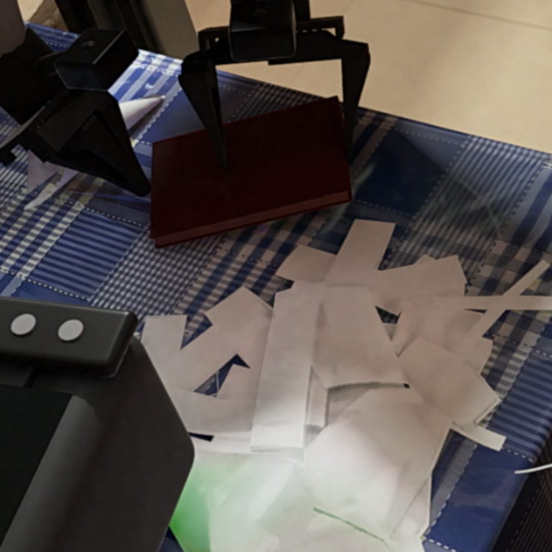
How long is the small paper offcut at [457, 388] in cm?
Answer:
7.0
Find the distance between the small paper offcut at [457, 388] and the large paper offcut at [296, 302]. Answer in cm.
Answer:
13.5
